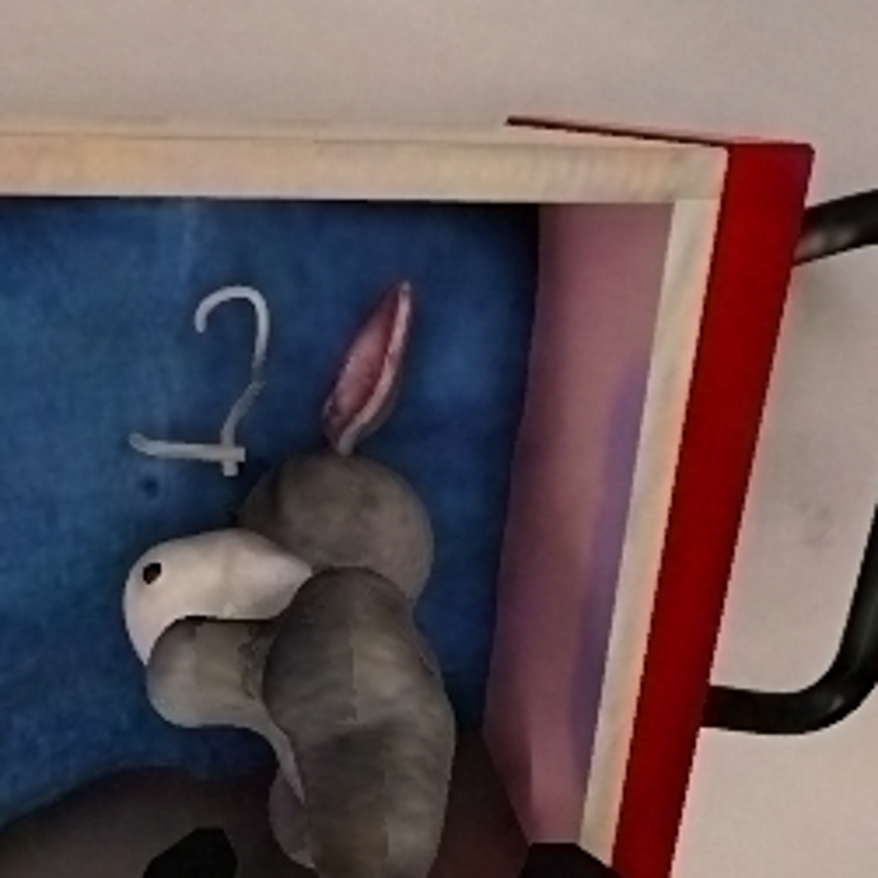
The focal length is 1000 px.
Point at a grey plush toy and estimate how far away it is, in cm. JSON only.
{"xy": [348, 722], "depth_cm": 11.8}
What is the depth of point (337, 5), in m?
0.174
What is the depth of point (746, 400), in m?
0.115
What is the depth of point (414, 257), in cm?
14.3
